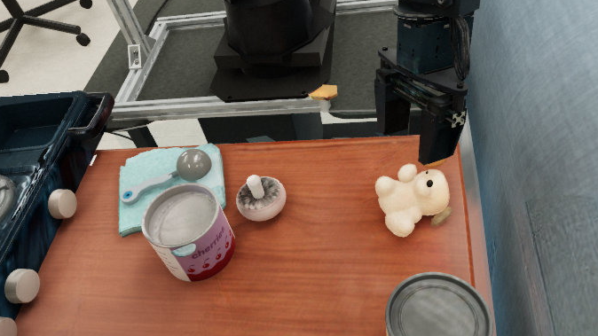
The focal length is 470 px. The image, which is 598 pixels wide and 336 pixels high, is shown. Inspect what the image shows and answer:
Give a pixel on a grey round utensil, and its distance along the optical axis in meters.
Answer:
[199,166], 0.462 meters

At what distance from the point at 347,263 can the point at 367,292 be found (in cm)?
3.1

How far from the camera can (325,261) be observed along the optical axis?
397 millimetres

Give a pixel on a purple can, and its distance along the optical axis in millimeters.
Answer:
[209, 255], 384 millimeters

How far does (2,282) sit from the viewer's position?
39.2cm

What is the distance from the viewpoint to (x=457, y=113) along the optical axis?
1.053 ft

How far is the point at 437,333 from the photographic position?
0.291 metres

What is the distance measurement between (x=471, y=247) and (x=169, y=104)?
42.1 cm

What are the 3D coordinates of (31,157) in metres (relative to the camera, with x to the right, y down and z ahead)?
(-0.274, -0.011, 0.479)

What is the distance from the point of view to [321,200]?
440mm

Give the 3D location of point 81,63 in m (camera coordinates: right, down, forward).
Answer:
(-0.928, -0.446, 2.001)

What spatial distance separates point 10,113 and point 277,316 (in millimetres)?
418

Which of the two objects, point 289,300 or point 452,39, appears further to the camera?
point 289,300

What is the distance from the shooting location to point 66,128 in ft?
1.647

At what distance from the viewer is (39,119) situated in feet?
1.843

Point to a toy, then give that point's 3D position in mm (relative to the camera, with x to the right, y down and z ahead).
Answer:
[409,196], at (92, 24, 392)

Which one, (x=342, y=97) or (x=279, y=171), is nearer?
(x=279, y=171)

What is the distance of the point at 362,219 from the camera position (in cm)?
41.9

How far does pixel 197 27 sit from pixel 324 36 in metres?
0.264

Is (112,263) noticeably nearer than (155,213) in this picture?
No
